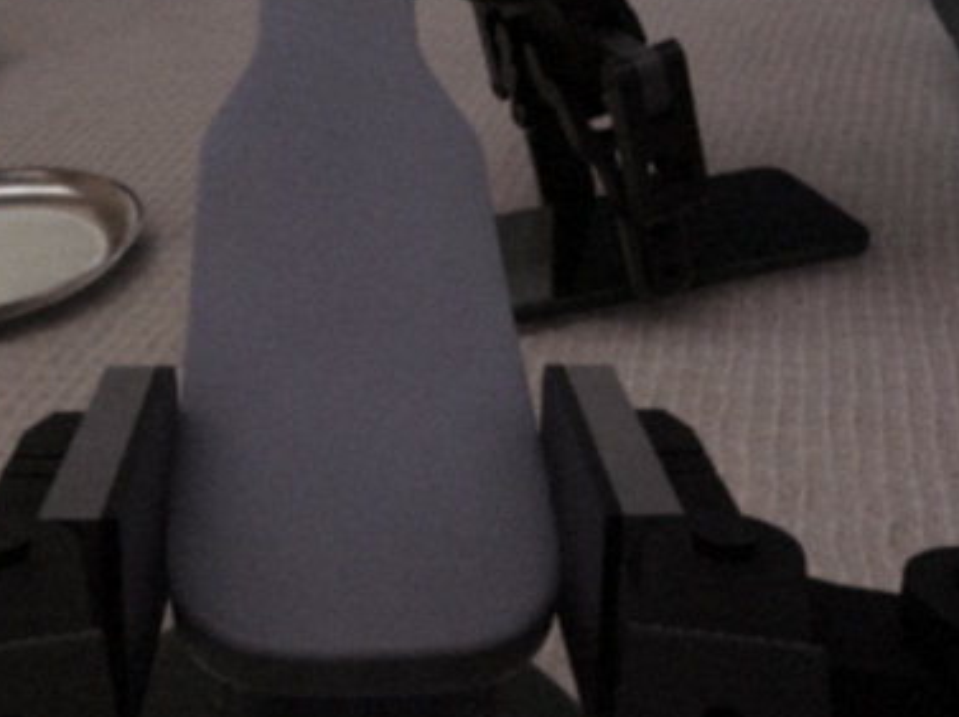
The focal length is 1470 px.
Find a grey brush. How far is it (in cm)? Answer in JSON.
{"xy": [390, 578], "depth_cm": 13.8}
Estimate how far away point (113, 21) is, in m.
0.891
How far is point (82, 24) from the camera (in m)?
0.890
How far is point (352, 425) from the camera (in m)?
0.155
